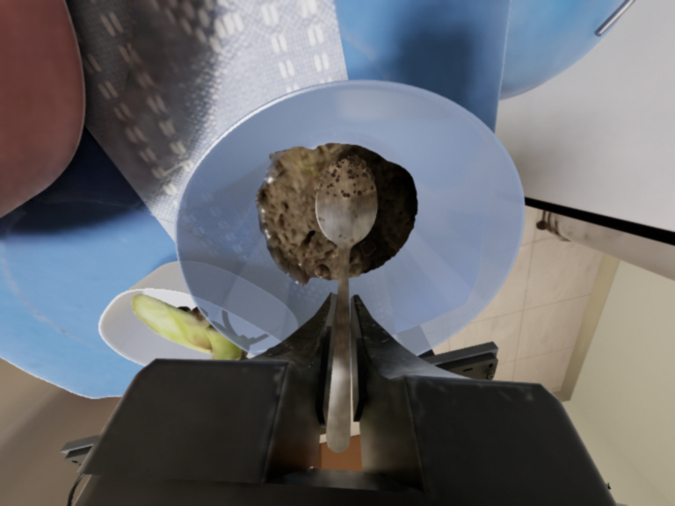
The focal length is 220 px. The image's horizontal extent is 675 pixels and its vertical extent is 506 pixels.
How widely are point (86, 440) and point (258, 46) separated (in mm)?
611

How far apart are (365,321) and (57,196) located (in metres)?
0.24

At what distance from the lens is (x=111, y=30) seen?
0.12 metres

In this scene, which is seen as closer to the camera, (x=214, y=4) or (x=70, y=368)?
(x=214, y=4)

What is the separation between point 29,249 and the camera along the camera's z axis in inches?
7.23

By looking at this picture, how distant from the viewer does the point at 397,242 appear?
204 mm

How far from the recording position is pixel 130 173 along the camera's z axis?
0.526 feet

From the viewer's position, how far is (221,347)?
16.2 centimetres

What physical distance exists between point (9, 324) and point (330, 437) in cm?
33.6

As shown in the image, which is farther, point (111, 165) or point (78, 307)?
point (78, 307)

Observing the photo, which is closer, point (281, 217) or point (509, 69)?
point (281, 217)

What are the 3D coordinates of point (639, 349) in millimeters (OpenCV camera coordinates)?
(1557, 496, 1156)

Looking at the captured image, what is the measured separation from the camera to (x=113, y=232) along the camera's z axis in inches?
7.20

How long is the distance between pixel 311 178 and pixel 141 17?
0.397 feet

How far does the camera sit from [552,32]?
1.079 ft

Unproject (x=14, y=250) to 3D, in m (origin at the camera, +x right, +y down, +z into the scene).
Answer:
(-0.264, -0.002, 0.183)

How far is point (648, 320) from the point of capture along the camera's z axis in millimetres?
1088
